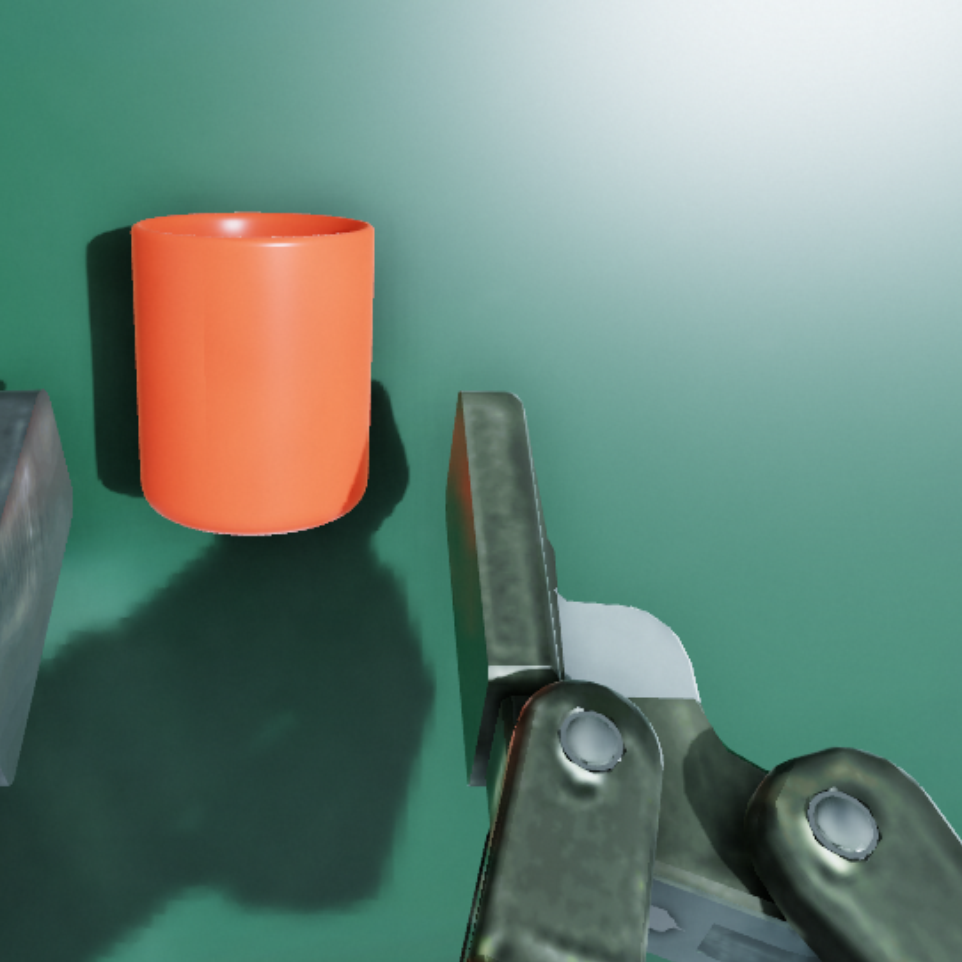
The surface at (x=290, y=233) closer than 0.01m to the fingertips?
no

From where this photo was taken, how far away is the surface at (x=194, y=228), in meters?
~0.135m

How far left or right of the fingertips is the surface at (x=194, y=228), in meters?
0.009m left

